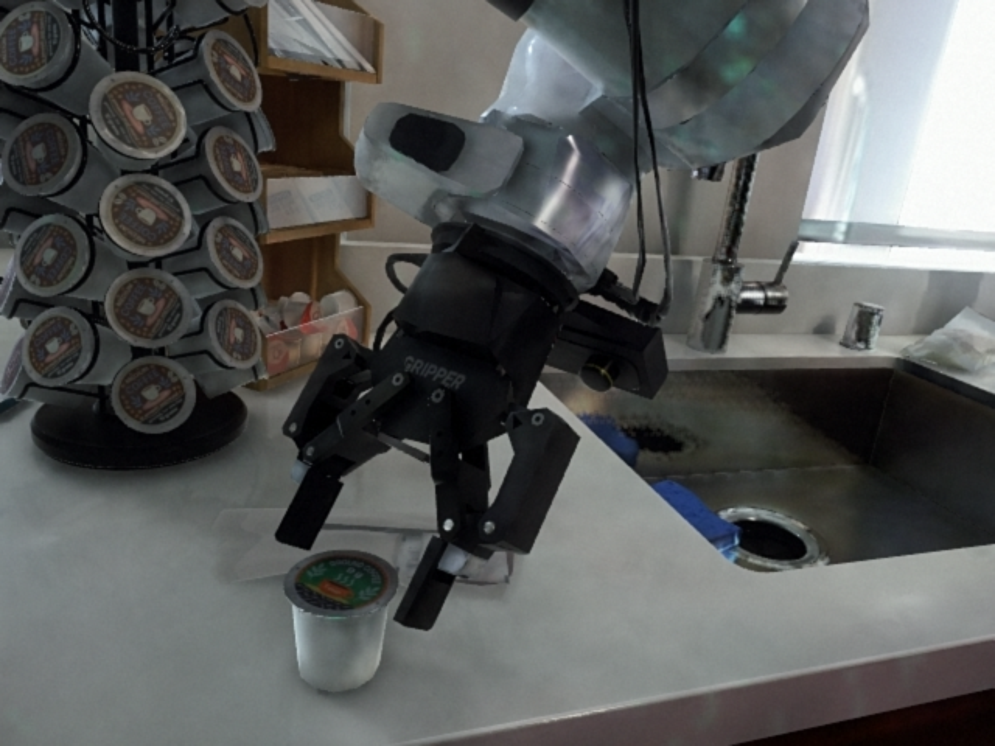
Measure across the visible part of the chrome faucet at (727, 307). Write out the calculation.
Actual span ~ 11.3 cm
Edge pixels: (718, 354), (736, 264)
Span in pixels = sqrt((736 - 718)**2 + (354 - 264)**2) = 92 px
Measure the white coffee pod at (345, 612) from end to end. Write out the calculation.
Actual span ~ 6.1 cm
Edge pixels: (334, 550), (360, 685)
Span in pixels = sqrt((360 - 334)**2 + (685 - 550)**2) = 137 px
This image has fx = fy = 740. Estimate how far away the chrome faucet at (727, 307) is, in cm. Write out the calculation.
Distance from the camera = focal length * actual span / span in pixels = 740 * 11.3 / 92 = 90.9 cm
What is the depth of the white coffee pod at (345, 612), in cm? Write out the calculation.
Distance from the camera = focal length * actual span / span in pixels = 740 * 6.1 / 137 = 32.9 cm
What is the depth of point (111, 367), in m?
0.480
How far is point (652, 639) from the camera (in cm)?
38.4
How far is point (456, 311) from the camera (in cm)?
32.2
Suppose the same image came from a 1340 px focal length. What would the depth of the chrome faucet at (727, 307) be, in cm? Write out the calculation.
Distance from the camera = focal length * actual span / span in pixels = 1340 * 11.3 / 92 = 164.6 cm
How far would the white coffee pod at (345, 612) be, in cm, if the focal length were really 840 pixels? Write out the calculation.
Distance from the camera = focal length * actual span / span in pixels = 840 * 6.1 / 137 = 37.4 cm
